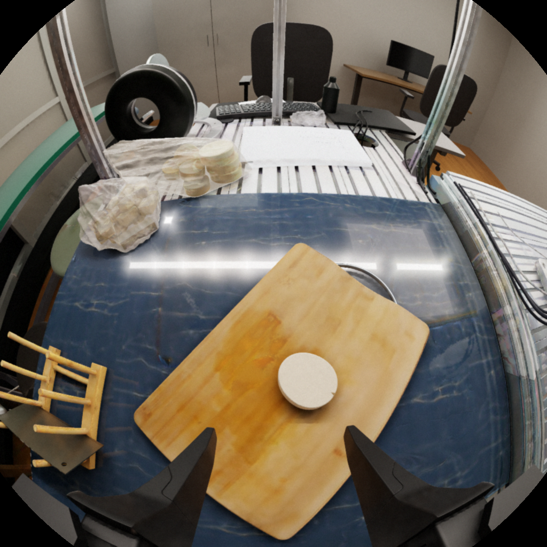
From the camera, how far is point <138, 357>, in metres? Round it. approximately 0.26 m
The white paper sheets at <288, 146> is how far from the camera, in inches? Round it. approximately 21 in
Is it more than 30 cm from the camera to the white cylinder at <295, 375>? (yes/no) no
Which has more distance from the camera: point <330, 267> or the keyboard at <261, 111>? the keyboard at <261, 111>
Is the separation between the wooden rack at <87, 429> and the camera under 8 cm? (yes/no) no
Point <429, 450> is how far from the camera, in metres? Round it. approximately 0.19 m
